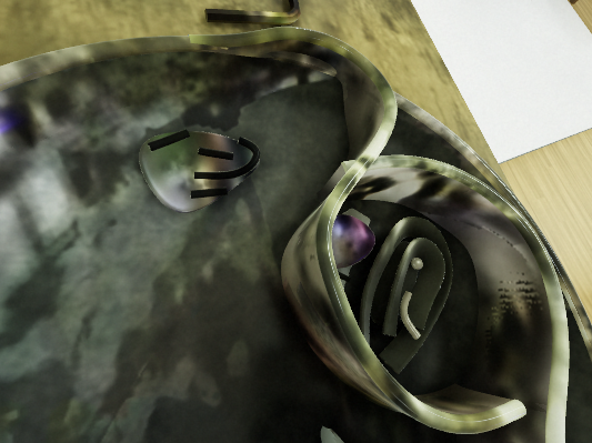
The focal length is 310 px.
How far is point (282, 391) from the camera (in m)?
0.124
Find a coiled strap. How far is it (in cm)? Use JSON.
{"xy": [394, 270], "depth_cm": 14.6}
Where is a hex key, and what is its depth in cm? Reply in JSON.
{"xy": [267, 18], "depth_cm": 19.7}
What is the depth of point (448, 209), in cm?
15.6
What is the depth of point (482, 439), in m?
0.122
